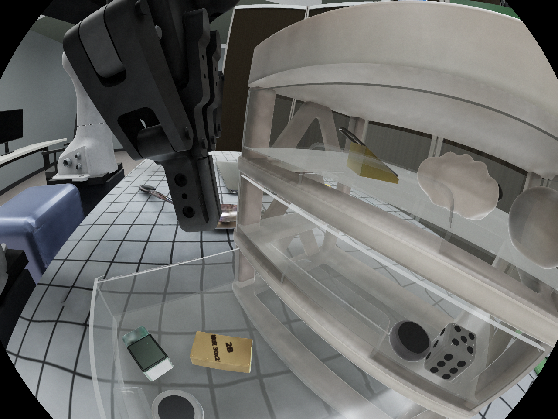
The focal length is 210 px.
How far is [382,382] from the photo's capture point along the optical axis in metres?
0.07

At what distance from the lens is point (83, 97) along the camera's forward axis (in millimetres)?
318

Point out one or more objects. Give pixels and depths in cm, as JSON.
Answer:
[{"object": "small rectangular block", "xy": [140, 342], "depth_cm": 9.2}, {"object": "yellow block", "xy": [230, 351], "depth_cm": 10.9}]

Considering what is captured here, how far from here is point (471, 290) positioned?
0.04 metres

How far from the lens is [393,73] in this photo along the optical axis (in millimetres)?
56

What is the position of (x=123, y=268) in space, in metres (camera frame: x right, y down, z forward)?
(-0.175, 0.067, 0.188)

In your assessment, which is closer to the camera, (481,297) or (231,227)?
(481,297)

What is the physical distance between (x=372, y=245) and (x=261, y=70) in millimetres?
109

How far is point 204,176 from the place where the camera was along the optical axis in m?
0.10

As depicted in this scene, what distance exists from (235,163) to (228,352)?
0.62 m

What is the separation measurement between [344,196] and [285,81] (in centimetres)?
7.6

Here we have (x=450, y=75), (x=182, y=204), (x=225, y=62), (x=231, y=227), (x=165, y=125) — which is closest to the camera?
(x=450, y=75)

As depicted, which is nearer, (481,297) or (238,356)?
(481,297)

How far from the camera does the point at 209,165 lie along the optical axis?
3.92 inches

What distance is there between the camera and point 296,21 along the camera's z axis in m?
0.96

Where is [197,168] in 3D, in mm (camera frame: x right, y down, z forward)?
(-38, -19, 93)

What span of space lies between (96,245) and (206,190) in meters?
0.24

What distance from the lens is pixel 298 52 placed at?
0.253 ft
